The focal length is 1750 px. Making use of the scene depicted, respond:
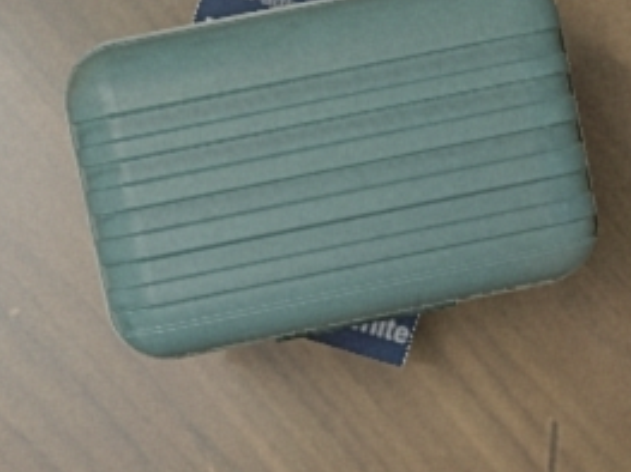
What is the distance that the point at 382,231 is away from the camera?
40.6 cm

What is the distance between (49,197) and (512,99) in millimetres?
145

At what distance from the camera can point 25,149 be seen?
19.04 inches

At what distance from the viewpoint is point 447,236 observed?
40.5 centimetres

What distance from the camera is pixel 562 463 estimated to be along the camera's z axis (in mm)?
491

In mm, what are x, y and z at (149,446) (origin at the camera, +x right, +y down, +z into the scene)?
(-46, 59, 489)

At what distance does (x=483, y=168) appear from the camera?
40.4cm

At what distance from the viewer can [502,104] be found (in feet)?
1.325

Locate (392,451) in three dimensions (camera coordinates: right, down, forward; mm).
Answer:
(22, 61, 490)

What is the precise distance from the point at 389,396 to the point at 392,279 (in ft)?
0.294

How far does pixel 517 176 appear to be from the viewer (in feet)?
1.326

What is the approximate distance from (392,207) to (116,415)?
125 mm

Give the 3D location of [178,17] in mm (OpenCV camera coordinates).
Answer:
(-37, -60, 482)

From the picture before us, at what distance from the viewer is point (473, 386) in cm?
49.0

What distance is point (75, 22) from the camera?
0.482m
